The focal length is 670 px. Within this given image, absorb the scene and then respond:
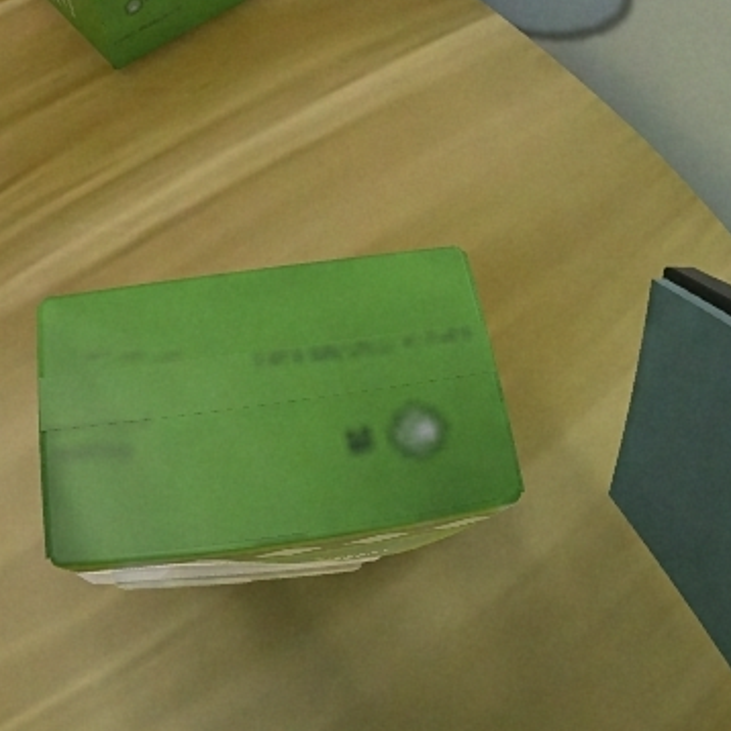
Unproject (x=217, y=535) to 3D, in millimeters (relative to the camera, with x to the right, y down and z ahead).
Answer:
(-18, 21, 80)

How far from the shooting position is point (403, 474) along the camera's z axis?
8.5cm

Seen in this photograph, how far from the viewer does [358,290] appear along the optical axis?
3.66 inches

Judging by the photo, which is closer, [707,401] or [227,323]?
[707,401]

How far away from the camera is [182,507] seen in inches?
3.17

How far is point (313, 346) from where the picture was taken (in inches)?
3.52

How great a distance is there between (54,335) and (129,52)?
0.181m

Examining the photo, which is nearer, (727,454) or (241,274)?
(727,454)

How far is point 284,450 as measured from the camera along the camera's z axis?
0.277ft

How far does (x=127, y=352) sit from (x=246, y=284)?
19mm

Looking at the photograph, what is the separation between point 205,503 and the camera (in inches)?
3.19

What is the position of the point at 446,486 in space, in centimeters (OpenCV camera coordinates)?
(1.1, 1.6, 8.6)

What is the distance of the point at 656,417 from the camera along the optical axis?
0.070m

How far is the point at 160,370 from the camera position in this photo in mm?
85

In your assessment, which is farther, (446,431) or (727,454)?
(446,431)

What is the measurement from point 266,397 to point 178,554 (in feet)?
0.076

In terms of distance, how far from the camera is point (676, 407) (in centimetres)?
6.6

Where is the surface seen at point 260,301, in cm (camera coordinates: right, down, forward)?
(-1.4, -0.9, 9.1)

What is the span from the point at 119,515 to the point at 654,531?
64 millimetres
